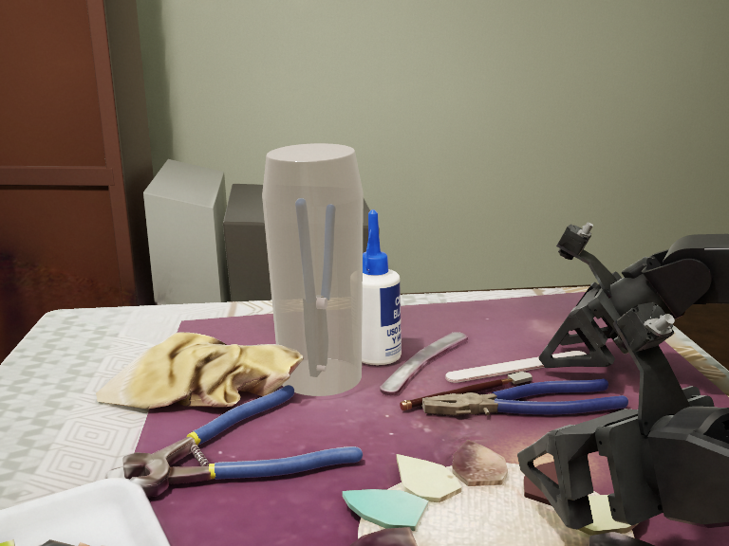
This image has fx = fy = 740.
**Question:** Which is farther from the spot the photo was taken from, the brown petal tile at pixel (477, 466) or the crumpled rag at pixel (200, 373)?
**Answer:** crumpled rag

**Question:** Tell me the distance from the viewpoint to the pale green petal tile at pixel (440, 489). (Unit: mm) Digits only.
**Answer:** 600

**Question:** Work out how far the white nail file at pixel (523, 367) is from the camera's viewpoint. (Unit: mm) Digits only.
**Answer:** 828

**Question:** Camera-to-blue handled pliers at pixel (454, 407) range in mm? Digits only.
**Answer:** 730

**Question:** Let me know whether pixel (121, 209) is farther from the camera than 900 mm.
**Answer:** yep

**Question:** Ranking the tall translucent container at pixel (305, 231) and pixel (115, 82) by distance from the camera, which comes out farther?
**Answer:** pixel (115, 82)

